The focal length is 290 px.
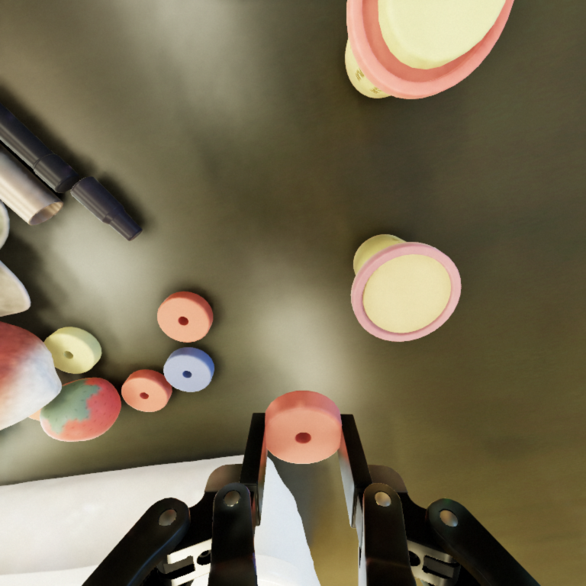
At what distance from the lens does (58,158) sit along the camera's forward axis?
16.2cm

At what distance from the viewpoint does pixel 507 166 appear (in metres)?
0.172

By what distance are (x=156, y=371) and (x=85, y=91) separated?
0.191 metres

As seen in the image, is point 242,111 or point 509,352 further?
point 509,352

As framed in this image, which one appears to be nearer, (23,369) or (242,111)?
(242,111)

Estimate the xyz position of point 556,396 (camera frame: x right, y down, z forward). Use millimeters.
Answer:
(225, 88, 248)

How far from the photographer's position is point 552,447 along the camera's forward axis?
276 millimetres

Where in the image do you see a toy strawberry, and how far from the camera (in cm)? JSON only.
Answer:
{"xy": [76, 400], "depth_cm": 20.9}

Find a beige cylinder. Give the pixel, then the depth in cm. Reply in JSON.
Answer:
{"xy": [33, 198], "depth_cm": 16.2}

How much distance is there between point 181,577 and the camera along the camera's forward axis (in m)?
0.089

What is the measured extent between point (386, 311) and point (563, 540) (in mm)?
437

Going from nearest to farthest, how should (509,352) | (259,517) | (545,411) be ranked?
(259,517) < (509,352) < (545,411)

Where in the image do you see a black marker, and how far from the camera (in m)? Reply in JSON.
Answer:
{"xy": [53, 166], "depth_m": 0.159}

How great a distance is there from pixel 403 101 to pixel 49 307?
0.269 metres

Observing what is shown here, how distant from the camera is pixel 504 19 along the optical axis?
9.8 centimetres

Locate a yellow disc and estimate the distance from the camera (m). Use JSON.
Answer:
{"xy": [69, 348], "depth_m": 0.215}

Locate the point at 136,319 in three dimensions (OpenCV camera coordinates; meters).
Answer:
(-0.117, 0.020, 0.217)

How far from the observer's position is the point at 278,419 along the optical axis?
126mm

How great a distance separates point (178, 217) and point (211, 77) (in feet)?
0.257

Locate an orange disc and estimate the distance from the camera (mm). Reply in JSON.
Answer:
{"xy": [314, 422], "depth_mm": 127}

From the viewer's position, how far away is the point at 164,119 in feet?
0.532

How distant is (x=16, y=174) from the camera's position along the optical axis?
159 millimetres
